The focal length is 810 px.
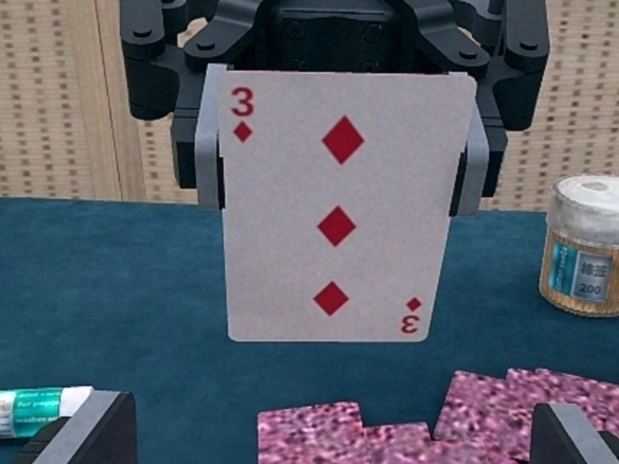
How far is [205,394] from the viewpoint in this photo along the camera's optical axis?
47.8 centimetres

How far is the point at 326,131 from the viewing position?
186mm

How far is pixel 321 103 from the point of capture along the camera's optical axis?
0.594ft

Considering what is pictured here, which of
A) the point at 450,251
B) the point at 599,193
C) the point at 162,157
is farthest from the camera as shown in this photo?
the point at 162,157

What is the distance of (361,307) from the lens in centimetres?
22.4

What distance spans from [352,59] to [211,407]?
274 millimetres

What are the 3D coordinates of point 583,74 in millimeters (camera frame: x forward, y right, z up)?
(1120, 376, 217)

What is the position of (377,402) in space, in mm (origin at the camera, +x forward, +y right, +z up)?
(470, 40, -100)

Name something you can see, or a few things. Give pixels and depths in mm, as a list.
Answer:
- playing card (319, 167): 193 mm

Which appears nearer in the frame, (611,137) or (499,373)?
(499,373)

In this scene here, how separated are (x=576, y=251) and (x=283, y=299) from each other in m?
0.371

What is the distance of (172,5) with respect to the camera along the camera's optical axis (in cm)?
25.7

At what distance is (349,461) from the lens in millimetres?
414

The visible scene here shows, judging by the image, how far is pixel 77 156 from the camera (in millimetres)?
1162

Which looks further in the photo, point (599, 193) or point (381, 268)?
point (599, 193)

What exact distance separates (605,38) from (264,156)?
1.030 meters

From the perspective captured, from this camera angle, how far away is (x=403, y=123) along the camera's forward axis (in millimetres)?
185
